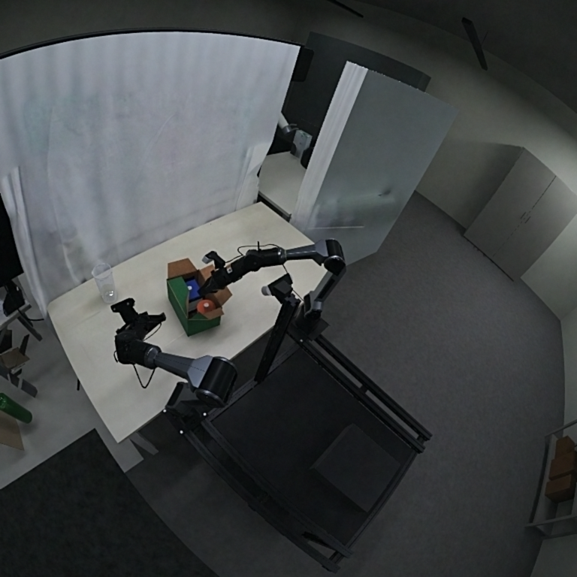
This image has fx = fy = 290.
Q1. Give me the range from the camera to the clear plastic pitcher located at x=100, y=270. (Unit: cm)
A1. It's 99.4 centimeters away.

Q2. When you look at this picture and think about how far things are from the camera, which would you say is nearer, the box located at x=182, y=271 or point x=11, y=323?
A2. Looks like the box located at x=182, y=271.

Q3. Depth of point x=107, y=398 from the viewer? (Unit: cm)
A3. 83.7 centimeters from the camera.

